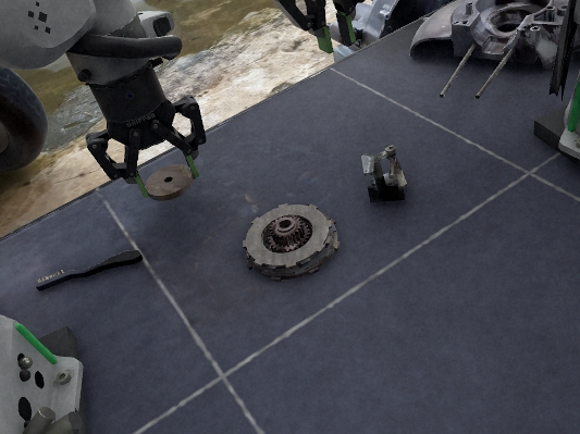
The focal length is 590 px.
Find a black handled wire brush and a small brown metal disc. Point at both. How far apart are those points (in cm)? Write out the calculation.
Black handled wire brush: pixel (123, 260), depth ≈ 71.9 cm
Small brown metal disc: pixel (174, 182), depth ≈ 76.5 cm
Difference in the image plane ≈ 11.2 cm
Depth difference = 76.5 - 71.9 = 4.6 cm
Total distance = √(difference in the image plane² + depth difference²) = √(11.2² + 4.6²) = 12.1 cm
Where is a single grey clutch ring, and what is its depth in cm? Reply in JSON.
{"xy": [318, 259], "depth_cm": 65.3}
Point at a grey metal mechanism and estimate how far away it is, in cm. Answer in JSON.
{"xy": [395, 177], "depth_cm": 69.9}
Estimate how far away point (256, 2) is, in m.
1.698
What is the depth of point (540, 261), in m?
0.595
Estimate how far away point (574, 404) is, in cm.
48.3
